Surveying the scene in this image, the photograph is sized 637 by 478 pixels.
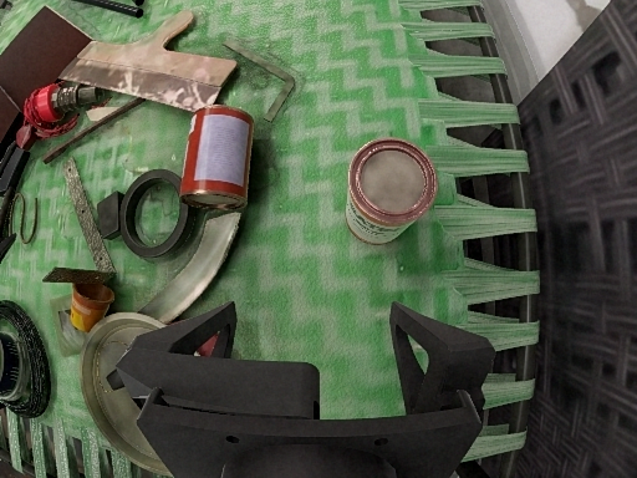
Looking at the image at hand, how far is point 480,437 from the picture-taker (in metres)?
0.30

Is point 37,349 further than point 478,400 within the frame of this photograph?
Yes

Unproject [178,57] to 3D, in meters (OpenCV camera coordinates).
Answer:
(-0.202, -0.261, 0.374)

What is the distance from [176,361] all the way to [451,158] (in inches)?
13.85

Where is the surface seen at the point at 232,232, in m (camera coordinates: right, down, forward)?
(-0.094, -0.007, 0.336)

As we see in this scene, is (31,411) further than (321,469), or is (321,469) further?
(31,411)

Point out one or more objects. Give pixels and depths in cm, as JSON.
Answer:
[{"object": "black pipe", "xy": [127, 10], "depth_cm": 39.1}, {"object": "curved silvery-grey strip", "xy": [197, 275], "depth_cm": 34.4}, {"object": "wide scraper", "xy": [113, 70], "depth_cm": 37.1}]

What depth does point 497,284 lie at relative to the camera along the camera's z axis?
31.8 cm

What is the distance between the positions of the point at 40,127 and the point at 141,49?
0.21m

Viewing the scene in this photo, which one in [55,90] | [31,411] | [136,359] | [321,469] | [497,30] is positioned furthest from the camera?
[497,30]

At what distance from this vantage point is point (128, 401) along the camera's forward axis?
0.32 metres

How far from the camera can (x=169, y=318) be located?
339 mm

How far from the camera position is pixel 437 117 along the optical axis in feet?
1.16

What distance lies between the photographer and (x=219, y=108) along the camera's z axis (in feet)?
0.98

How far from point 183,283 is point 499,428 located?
44.6cm

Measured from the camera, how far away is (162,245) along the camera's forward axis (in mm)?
335

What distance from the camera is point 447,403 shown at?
99 millimetres

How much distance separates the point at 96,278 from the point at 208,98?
26.9 cm
